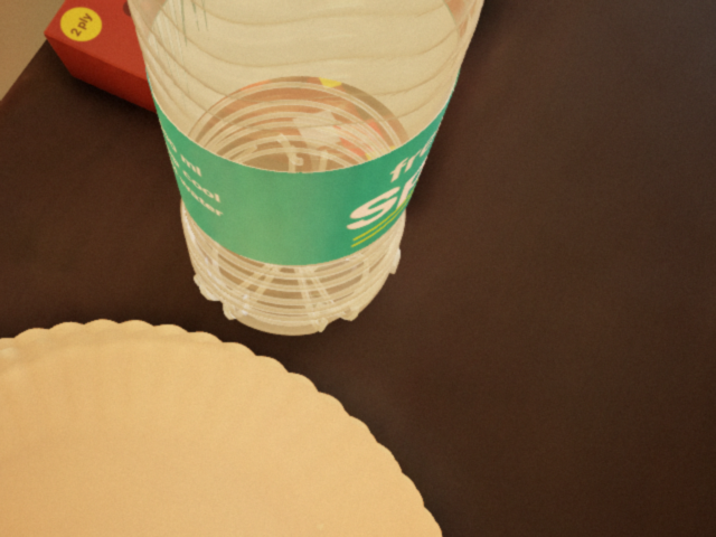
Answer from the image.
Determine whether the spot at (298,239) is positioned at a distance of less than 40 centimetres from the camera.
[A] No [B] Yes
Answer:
[B]
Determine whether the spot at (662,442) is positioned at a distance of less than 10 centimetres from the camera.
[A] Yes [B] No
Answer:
[B]
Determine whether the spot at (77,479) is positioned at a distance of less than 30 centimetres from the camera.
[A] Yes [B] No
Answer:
[A]
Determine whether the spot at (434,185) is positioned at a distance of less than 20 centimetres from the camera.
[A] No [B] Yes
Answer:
[A]
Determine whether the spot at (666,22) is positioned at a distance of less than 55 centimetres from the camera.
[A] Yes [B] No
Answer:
[A]
